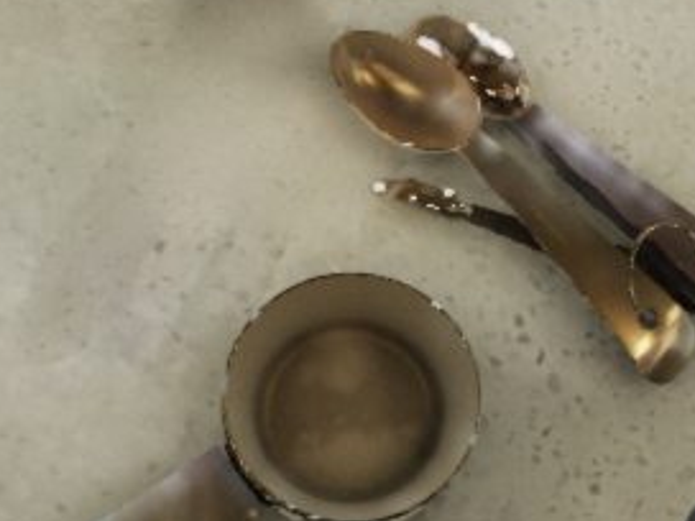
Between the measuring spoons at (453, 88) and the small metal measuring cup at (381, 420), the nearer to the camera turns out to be the small metal measuring cup.
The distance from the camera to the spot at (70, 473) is 18.4 cm.
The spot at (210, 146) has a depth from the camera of 22.7 cm.
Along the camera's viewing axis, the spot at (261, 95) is 23.5 cm out.
